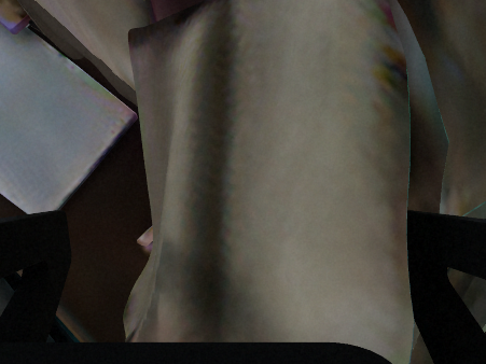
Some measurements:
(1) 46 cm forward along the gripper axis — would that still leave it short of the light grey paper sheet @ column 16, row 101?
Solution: no
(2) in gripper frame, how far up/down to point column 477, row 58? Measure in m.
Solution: up: 0.043
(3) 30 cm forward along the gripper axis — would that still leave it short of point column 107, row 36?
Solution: no
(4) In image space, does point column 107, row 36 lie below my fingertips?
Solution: no
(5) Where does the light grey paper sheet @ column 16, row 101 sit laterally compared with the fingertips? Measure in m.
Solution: left: 0.135
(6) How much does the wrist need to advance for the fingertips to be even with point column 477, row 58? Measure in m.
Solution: 0.006
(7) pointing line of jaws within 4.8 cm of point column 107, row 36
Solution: no
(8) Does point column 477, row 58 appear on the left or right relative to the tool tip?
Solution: right
